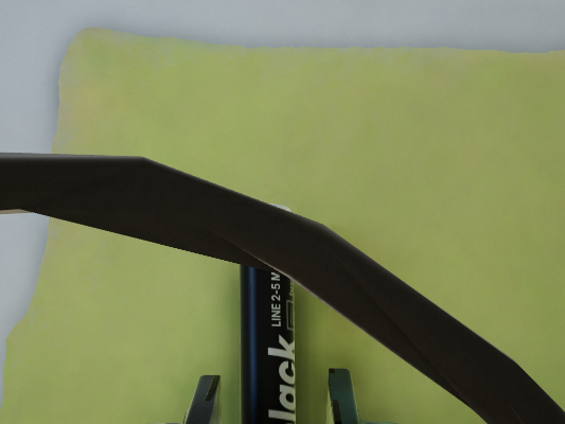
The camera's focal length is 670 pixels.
Depth of point column 191, row 10 from the viewer, in inches? Digits only.
10.8
Depth of point column 561, row 123 from the viewer, in inches? Digits only.
10.1
Give me the range from the camera to point column 418, row 106. Report lengths in inches. Digits only.
10.2
does point column 123, row 123 sit further than 4 inches away from the lens
Yes or no?
yes
From point column 191, row 10, how far is point column 367, row 59, in inches? Digits only.
2.9
How much distance separates the camera from point column 345, row 331, in inches? Digits only.
9.2
